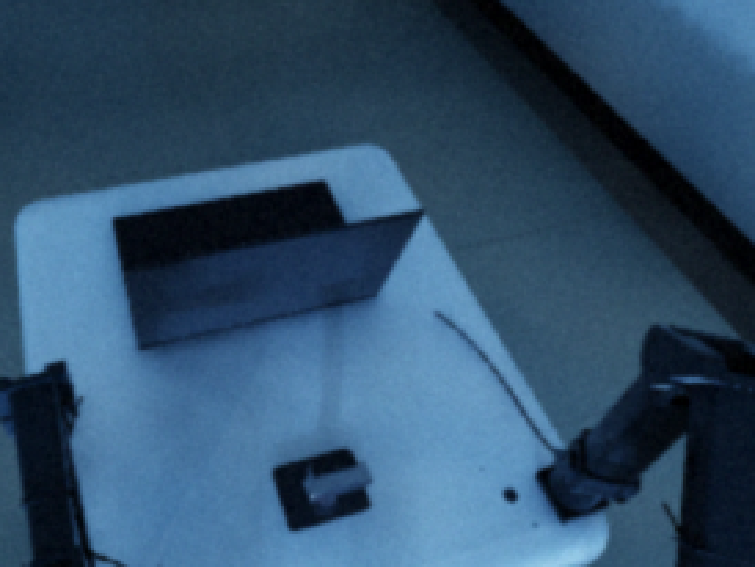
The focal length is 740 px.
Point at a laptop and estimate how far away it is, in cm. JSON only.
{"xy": [197, 246], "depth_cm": 120.2}
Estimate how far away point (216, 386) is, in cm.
104.7
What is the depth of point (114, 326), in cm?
111.0
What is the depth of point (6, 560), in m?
1.58
